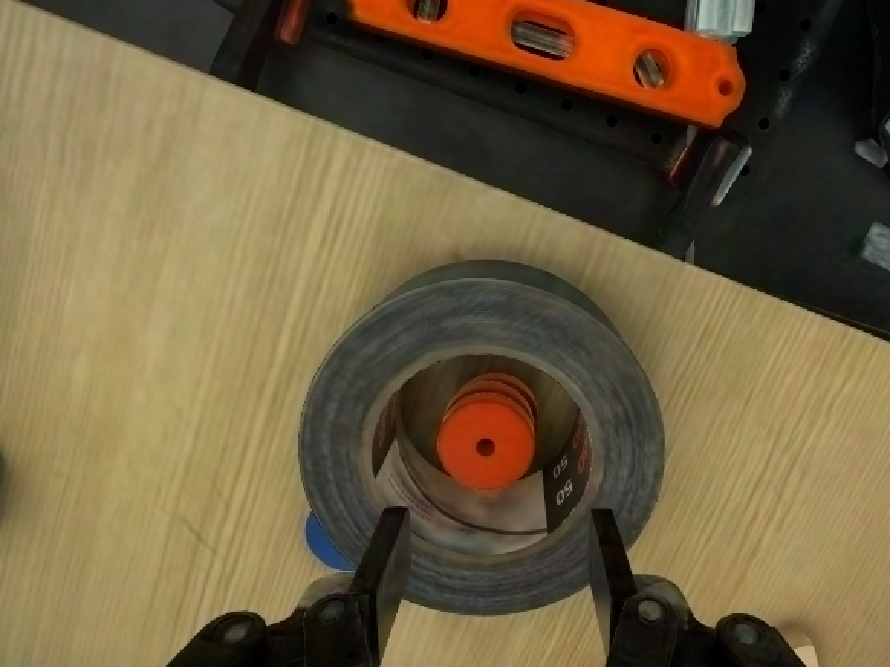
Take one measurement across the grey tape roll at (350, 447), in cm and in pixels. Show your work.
Physical size ≈ 12.6 cm
Opposite edges: (345, 558), (617, 332)
Size in the image = sqrt((617 - 345)^2 + (558 - 332)^2) = 354 px
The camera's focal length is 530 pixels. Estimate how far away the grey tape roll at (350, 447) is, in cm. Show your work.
Depth = focal length * physical size / size in the image = 530 * 12.6 / 354 = 18.9 cm
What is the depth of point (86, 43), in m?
0.20
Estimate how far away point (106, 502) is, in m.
0.24
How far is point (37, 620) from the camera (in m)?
0.25
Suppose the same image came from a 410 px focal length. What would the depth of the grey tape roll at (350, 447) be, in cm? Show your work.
Depth = focal length * physical size / size in the image = 410 * 12.6 / 354 = 14.6 cm
